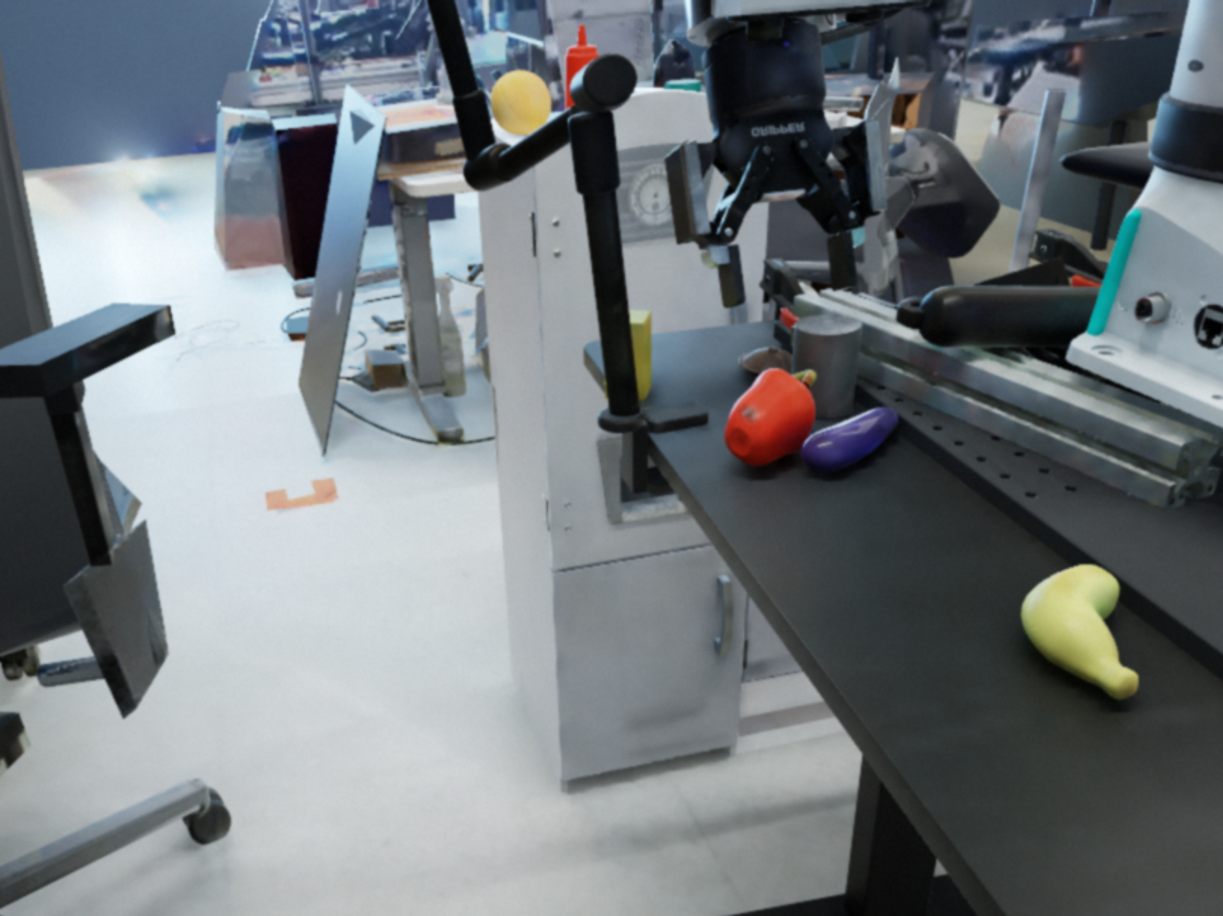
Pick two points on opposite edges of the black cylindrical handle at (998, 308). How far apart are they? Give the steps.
Physical size ~ 3.8 cm
Edge pixels: (998, 286), (998, 346)
Size in the image = 346 - 286 = 60 px
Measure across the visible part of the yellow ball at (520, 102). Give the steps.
Physical size ~ 6.6 cm
Edge pixels: (490, 102), (550, 102)
Size in the image = 550 - 490 = 60 px
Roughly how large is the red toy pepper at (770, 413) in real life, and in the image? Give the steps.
Physical size ~ 6.3 cm
Edge pixels: (768, 463), (772, 368)
Size in the image = sqrt((772 - 768)**2 + (463 - 368)**2) = 95 px
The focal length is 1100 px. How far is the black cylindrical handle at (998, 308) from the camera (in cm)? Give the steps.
Depth = focal length * physical size / size in the image = 1100 * 3.8 / 60 = 69.7 cm
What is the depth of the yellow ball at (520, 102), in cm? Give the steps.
Depth = focal length * physical size / size in the image = 1100 * 6.6 / 60 = 121.0 cm
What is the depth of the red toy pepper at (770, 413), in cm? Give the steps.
Depth = focal length * physical size / size in the image = 1100 * 6.3 / 95 = 72.9 cm
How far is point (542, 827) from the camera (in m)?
1.456
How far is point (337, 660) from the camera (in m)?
1.824
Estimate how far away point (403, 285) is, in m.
2.577
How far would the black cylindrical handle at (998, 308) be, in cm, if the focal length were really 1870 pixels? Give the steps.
Depth = focal length * physical size / size in the image = 1870 * 3.8 / 60 = 118.4 cm
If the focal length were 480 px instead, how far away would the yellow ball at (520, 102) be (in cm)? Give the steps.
Depth = focal length * physical size / size in the image = 480 * 6.6 / 60 = 52.8 cm
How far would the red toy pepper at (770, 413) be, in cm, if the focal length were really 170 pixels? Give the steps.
Depth = focal length * physical size / size in the image = 170 * 6.3 / 95 = 11.3 cm
